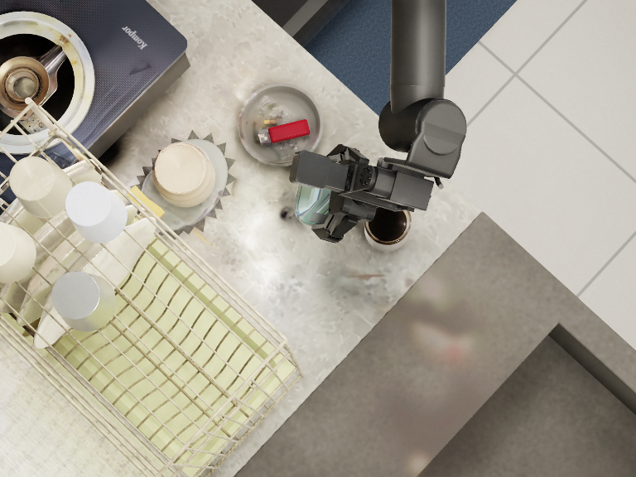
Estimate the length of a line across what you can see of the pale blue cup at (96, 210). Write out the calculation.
True size ≈ 6.4 cm
Edge pixels: (77, 230), (114, 192)
Apparent size = sqrt((114 - 77)^2 + (230 - 192)^2) = 53 px
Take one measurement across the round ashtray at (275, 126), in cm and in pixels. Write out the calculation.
True size ≈ 13.1 cm
Edge pixels: (243, 146), (316, 101)
Apparent size = sqrt((316 - 243)^2 + (146 - 101)^2) = 86 px
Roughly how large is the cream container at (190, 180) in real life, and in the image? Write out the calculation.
True size ≈ 9.0 cm
Edge pixels: (159, 191), (209, 157)
Apparent size = sqrt((209 - 159)^2 + (191 - 157)^2) = 60 px
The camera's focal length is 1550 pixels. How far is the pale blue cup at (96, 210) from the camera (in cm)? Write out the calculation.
Distance = focal length * true size / apparent size = 1550 * 6.4 / 53 = 187.2 cm
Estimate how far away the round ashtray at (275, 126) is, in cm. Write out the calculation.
Distance = focal length * true size / apparent size = 1550 * 13.1 / 86 = 236.1 cm
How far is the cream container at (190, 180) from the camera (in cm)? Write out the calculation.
Distance = focal length * true size / apparent size = 1550 * 9.0 / 60 = 232.5 cm
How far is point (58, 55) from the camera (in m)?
2.27
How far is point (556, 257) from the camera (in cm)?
314.5
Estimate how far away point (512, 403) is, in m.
2.49
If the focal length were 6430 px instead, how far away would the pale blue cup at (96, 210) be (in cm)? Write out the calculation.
Distance = focal length * true size / apparent size = 6430 * 6.4 / 53 = 776.5 cm
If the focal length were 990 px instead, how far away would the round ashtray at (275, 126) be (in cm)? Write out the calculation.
Distance = focal length * true size / apparent size = 990 * 13.1 / 86 = 150.8 cm
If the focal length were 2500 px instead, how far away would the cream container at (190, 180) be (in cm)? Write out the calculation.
Distance = focal length * true size / apparent size = 2500 * 9.0 / 60 = 375.0 cm
